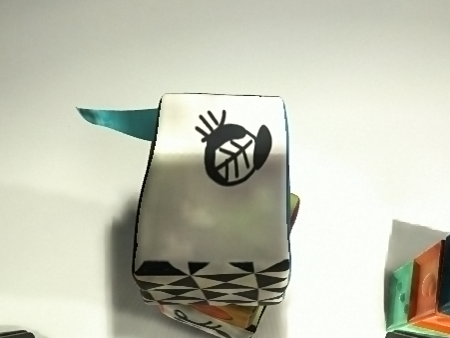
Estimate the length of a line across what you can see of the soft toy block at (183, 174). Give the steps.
Actual size ≈ 10.0 cm
Edge pixels: (182, 93), (185, 304)
Apparent size = √((185 - 182)² + (304 - 93)²) = 211 px
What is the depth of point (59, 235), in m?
0.427
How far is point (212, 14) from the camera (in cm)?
51.3
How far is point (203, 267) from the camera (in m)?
0.176
